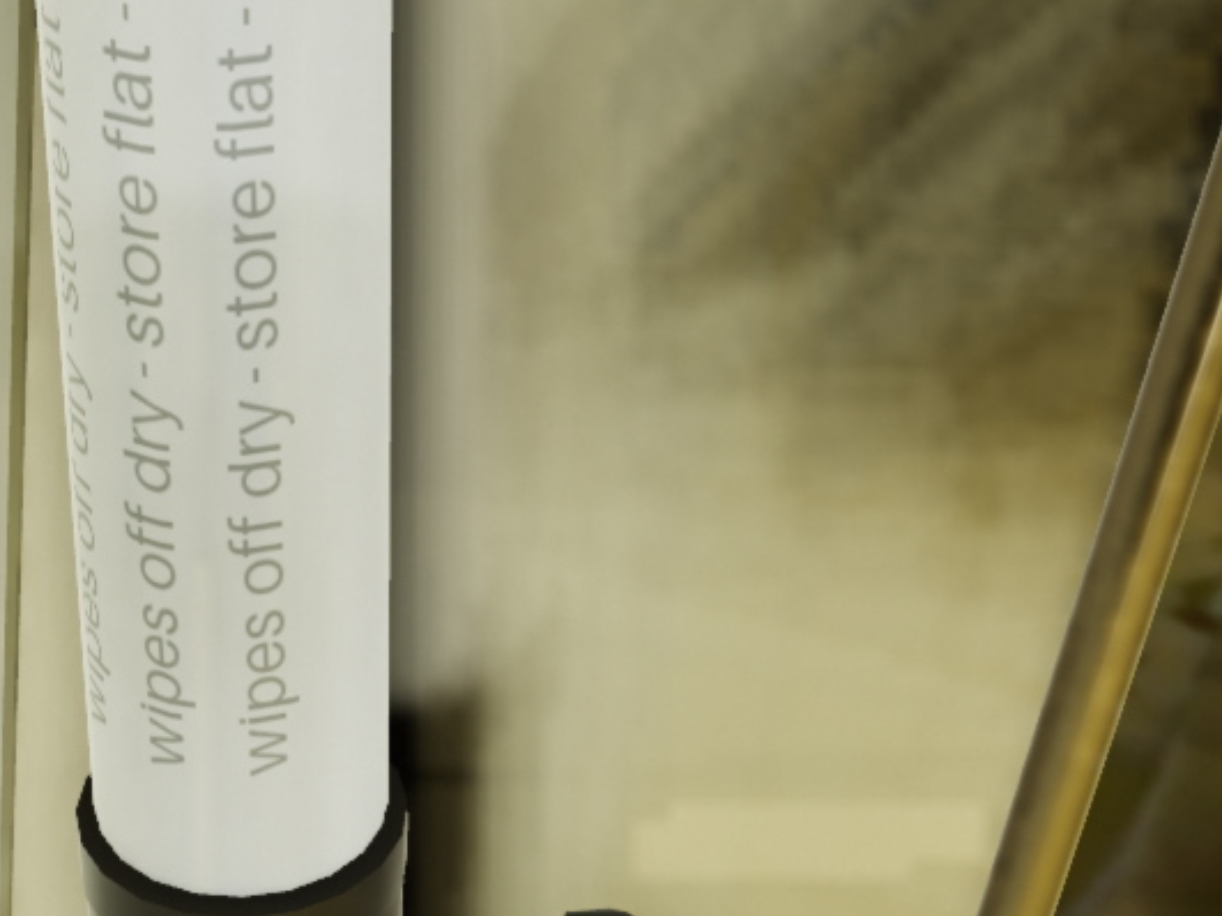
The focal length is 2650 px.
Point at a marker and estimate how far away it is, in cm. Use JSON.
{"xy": [194, 670], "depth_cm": 12.8}
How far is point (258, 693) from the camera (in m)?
0.13
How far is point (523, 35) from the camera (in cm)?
12.3
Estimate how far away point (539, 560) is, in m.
0.14
